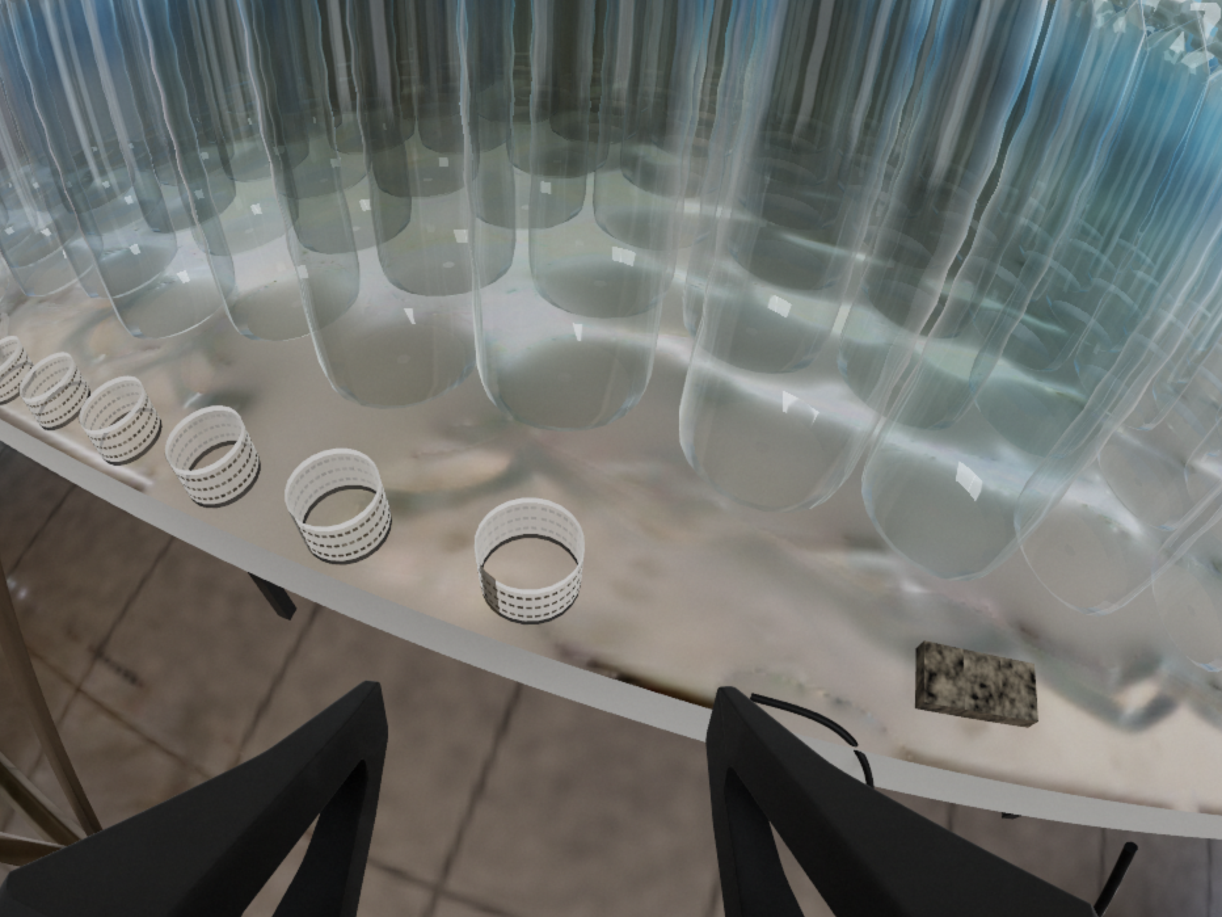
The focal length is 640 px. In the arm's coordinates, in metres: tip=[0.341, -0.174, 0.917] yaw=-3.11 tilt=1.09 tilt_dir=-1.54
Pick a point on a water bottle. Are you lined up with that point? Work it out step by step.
Water bottle: at (972, 466)
Where the gripper would land, going straight down: (544, 891)
Error right in the picture ≈ 0.123 m
Error up in the picture ≈ 0.071 m
Picture right, in the arm's axes = (cos(yaw), sin(yaw)) = (cos(-3.11), sin(-3.11)) = (-1.000, -0.032)
Picture up, in the arm's axes = (-sin(yaw), cos(yaw)) = (0.032, -1.000)
Move = error right × picture right + error up × picture up = 0.123 × (-1.000, -0.032) + 0.071 × (0.032, -1.000) = (-0.121, -0.075) m
Target = tip + move = (0.341, -0.174) + (-0.121, -0.075) = (0.220, -0.249) m
Length of the move = √((-0.121)² + (-0.075)²) = 0.142 m
Lined up (within 0.02 m)? 0.142 ≥ 0.02, so no
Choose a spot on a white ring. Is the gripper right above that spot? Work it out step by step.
White ring: at (47, 399)
Where the gripper would land, going straight down: (544, 891)
Error right in the picture ≈ -0.235 m
Error up in the picture ≈ 0.128 m
Picture right, in the arm's axes = (cos(yaw), sin(yaw)) = (cos(-3.11), sin(-3.11)) = (-1.000, -0.032)
Picture up, in the arm's axes = (-sin(yaw), cos(yaw)) = (0.032, -1.000)
Move = error right × picture right + error up × picture up = -0.235 × (-1.000, -0.032) + 0.128 × (0.032, -1.000) = (0.239, -0.120) m
Target = tip + move = (0.341, -0.174) + (0.239, -0.120) = (0.580, -0.294) m
Length of the move = √(0.239² + (-0.120)²) = 0.267 m
Lined up (within 0.02 m)? 0.267 ≥ 0.02, so no
